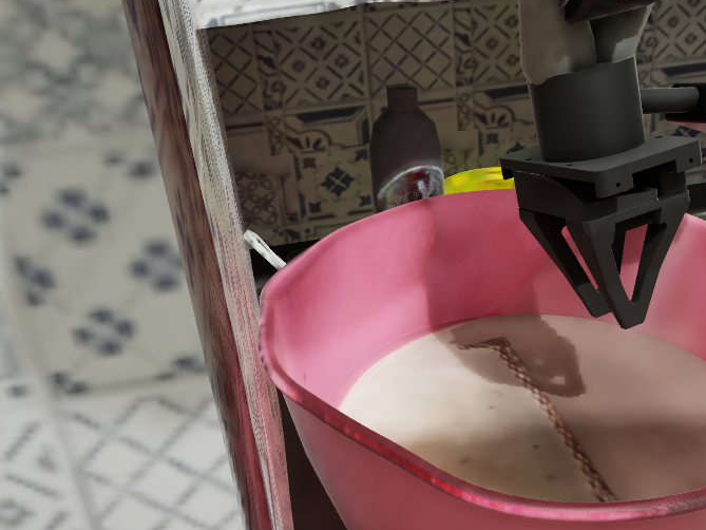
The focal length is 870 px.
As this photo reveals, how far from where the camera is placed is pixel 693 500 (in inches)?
13.99

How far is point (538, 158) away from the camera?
471 mm

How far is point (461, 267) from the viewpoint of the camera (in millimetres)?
640

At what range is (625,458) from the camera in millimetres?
494

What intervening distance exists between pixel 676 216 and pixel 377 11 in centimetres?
47.4

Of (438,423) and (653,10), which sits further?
(653,10)

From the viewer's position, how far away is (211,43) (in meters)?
0.84

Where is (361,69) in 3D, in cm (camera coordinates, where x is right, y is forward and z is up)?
(0.9, 86.7, 19.4)

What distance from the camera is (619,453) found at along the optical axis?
1.634 ft

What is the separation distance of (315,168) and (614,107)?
0.50 meters

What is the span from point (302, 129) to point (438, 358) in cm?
36.1

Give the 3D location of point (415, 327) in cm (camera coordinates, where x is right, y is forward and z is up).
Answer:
(4.6, 64.1, -4.7)

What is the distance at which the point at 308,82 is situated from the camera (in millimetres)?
866

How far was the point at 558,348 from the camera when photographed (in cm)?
60.4

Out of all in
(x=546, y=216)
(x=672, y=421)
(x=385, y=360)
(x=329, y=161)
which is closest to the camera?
(x=546, y=216)

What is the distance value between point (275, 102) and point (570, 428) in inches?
18.97

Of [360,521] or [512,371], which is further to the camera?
[512,371]
